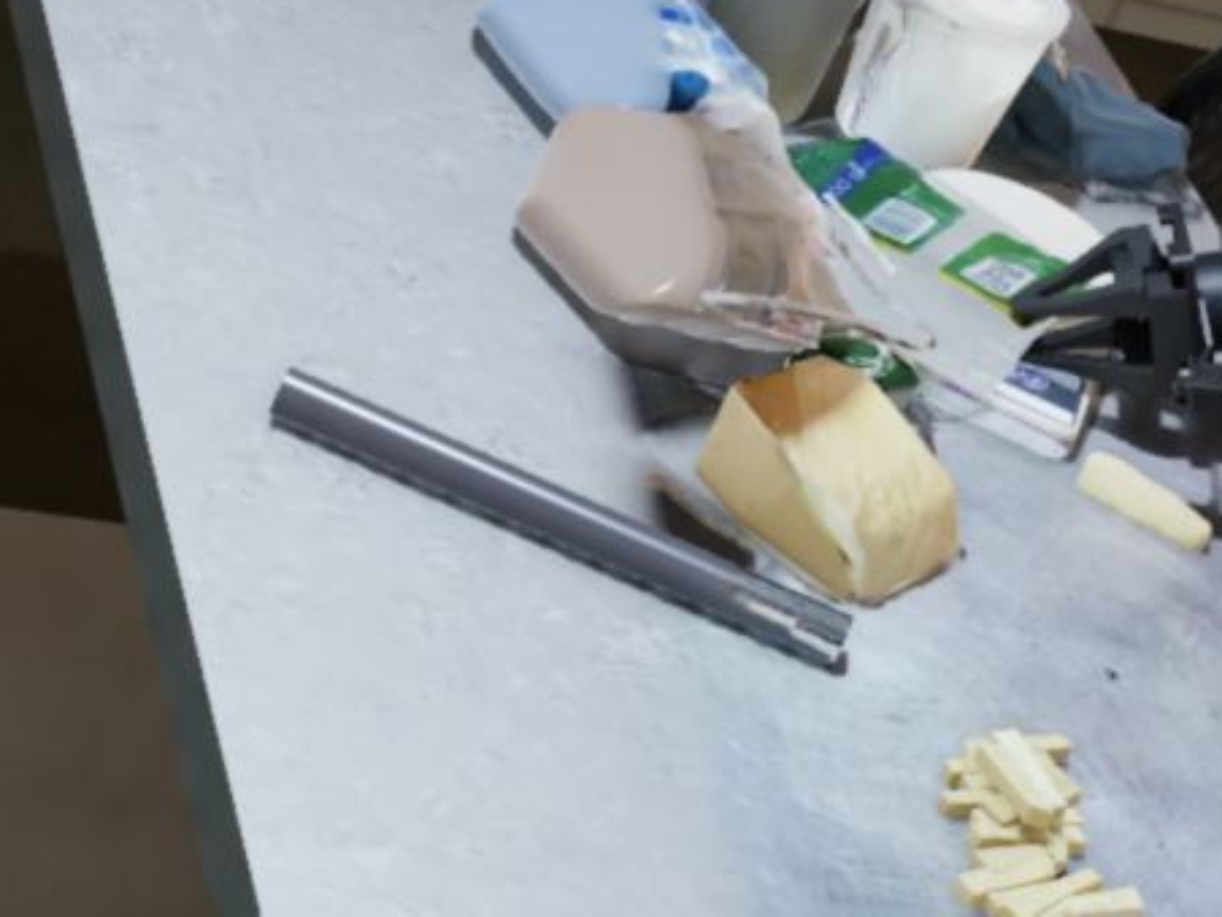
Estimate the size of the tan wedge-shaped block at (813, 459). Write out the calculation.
True size ≈ 13.7 cm
Edges: (741, 381), (922, 576)
Apparent size = √((922 - 741)² + (576 - 381)²) = 266 px
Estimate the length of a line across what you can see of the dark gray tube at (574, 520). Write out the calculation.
True size ≈ 29.9 cm
Edges: (278, 389), (843, 640)
Apparent size = √((843 - 278)² + (640 - 389)²) = 618 px
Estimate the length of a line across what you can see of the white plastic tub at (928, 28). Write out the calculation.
True size ≈ 10.3 cm
Edges: (865, 22), (1026, 76)
Apparent size = √((1026 - 865)² + (76 - 22)²) = 170 px
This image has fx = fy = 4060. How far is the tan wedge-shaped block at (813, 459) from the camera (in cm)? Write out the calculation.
Distance from the camera = focal length · true size / apparent size = 4060 · 13.7 / 266 = 209.1 cm
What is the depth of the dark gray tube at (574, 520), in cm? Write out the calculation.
Distance from the camera = focal length · true size / apparent size = 4060 · 29.9 / 618 = 196.4 cm
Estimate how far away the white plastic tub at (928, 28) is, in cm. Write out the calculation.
Distance from the camera = focal length · true size / apparent size = 4060 · 10.3 / 170 = 246.0 cm
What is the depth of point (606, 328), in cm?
217.3
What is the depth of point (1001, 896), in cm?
186.1
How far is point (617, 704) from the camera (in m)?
1.888
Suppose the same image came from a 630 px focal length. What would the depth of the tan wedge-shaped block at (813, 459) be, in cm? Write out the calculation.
Distance from the camera = focal length · true size / apparent size = 630 · 13.7 / 266 = 32.4 cm
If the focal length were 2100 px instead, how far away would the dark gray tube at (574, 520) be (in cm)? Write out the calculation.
Distance from the camera = focal length · true size / apparent size = 2100 · 29.9 / 618 = 101.6 cm
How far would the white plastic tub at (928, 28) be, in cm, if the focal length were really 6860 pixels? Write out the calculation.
Distance from the camera = focal length · true size / apparent size = 6860 · 10.3 / 170 = 415.6 cm
